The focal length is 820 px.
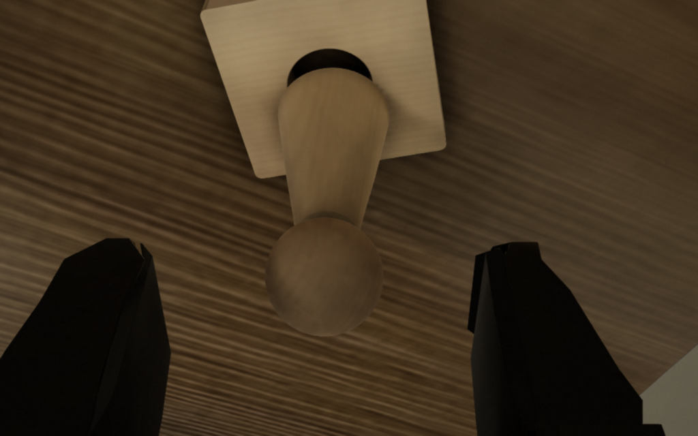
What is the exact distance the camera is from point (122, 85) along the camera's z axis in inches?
7.39

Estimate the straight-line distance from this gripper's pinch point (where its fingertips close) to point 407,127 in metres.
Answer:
0.057

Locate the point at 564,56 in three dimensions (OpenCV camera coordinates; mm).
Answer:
(47, -36, 181)

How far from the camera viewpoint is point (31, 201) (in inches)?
8.30

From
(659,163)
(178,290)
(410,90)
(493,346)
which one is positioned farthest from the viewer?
(178,290)

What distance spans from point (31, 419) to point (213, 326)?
139mm

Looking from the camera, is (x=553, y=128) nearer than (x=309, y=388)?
Yes

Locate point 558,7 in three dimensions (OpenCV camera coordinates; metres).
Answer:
(0.044, -0.045, 0.173)

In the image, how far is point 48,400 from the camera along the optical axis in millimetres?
103

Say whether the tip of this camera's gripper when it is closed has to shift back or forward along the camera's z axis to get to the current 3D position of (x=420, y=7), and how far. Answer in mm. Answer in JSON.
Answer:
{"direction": "forward", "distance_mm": 25}

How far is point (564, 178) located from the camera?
203 mm

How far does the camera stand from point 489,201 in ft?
0.682

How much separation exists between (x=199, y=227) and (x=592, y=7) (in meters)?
0.110

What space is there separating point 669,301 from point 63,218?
16.7cm

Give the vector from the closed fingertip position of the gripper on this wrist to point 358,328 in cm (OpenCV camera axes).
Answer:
(0.7, 2.0, 10.2)

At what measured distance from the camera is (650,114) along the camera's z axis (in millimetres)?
190

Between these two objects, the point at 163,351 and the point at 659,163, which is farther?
the point at 659,163

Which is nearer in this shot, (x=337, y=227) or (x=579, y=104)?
(x=337, y=227)

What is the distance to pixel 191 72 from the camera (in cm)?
18.5

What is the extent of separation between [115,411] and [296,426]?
173 mm

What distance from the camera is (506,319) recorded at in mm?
114

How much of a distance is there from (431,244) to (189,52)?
0.080 m

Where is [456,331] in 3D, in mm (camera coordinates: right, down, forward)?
(31, 33, 240)

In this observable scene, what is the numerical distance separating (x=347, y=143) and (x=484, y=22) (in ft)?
0.145

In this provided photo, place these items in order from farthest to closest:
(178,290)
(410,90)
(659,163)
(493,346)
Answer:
(178,290)
(659,163)
(410,90)
(493,346)

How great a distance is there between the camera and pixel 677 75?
183 millimetres

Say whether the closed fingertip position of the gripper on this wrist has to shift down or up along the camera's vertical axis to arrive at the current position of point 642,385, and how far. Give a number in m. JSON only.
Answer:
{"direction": "down", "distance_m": 0.040}
